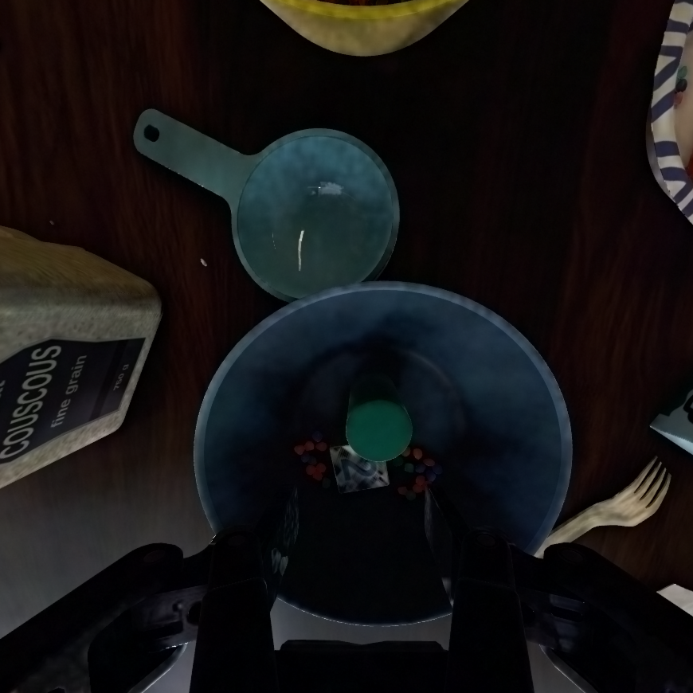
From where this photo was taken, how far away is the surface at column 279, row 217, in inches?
approx. 7.3 inches
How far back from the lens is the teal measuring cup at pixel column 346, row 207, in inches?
approx. 7.2 inches
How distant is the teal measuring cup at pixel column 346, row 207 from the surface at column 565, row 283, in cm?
approx. 13.9 centimeters
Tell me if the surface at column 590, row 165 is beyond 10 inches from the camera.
no
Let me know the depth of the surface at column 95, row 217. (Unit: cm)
approx. 20.2 centimeters
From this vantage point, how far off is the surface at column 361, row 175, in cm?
approx. 16.8 centimeters
